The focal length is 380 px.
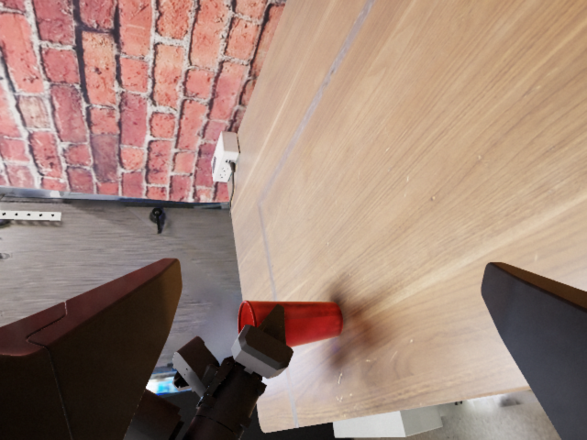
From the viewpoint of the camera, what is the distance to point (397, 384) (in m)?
0.438

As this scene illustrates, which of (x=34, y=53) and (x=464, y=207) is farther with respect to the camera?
(x=34, y=53)

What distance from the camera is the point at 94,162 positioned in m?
1.052

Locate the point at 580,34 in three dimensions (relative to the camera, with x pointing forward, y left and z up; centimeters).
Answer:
(26.9, -20.2, 13.1)

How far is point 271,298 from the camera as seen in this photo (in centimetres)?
80.4

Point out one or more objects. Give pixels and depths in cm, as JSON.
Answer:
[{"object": "white power outlet box", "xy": [228, 143], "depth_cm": 102.3}]

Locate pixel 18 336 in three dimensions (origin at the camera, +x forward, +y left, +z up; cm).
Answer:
(6.1, 4.4, -1.9)

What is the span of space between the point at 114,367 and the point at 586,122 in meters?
0.319

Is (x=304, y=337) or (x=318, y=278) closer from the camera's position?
(x=304, y=337)

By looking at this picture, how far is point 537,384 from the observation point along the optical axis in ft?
0.287

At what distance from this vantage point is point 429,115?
1.309ft

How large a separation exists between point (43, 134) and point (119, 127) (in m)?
0.175

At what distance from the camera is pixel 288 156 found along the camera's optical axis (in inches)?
28.83

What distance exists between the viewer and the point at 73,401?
6.4cm

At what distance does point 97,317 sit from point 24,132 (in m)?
1.070

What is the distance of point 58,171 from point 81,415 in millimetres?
1172

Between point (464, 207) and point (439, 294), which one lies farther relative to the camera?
point (439, 294)

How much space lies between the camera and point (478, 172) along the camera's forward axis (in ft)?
1.128
